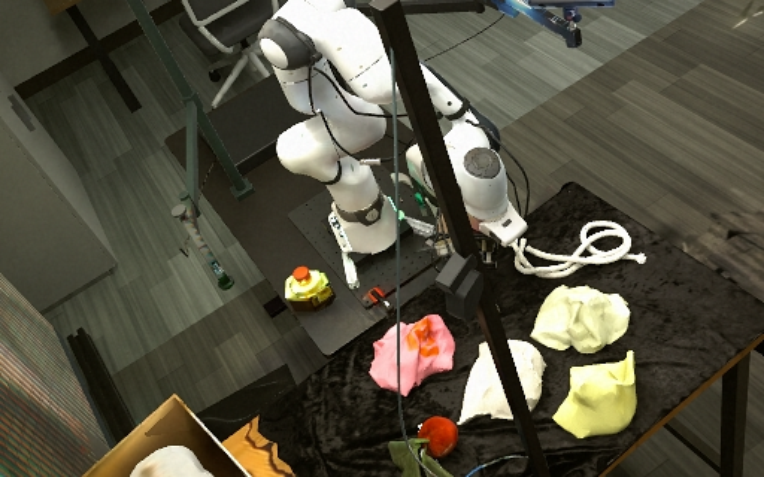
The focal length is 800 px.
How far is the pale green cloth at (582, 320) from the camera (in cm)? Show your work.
Actual size ≈ 17.7 cm
Endpoints: (540, 309), (624, 331)
Apparent size = √((624 − 540)² + (331 − 309)²) = 87 px
Depth = focal length × actual size / apparent size = 800 × 17.7 / 87 = 162.8 cm
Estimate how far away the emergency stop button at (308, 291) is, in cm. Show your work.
Actual size ≈ 12.2 cm
Endpoints: (297, 268), (318, 311)
Apparent size = √((318 − 297)² + (311 − 268)²) = 48 px
Depth = focal length × actual size / apparent size = 800 × 12.2 / 48 = 203.3 cm
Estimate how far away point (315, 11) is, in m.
1.51
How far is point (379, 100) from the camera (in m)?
1.52
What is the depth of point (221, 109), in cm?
265.9
